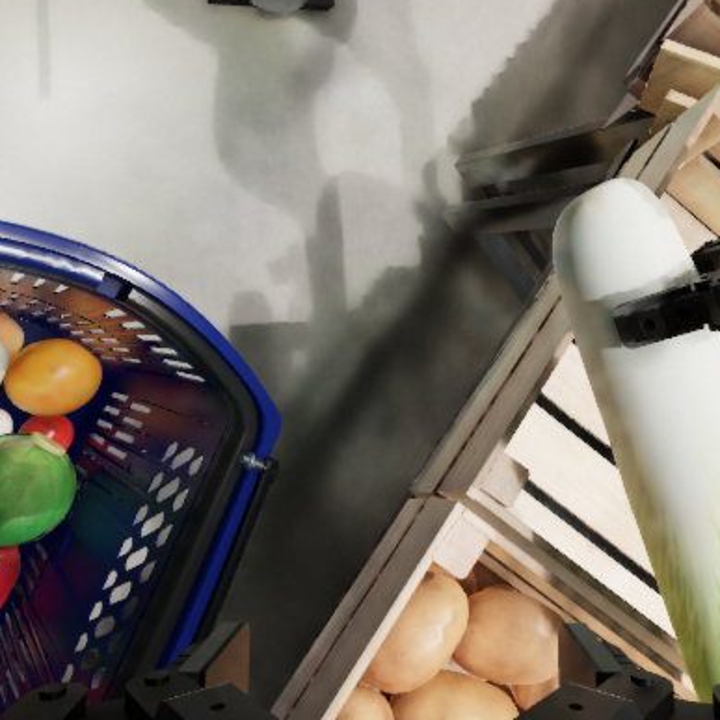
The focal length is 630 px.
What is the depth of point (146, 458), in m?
0.563
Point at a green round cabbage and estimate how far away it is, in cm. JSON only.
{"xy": [32, 473], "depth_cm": 57.0}
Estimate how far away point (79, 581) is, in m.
0.558
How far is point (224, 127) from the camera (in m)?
0.799
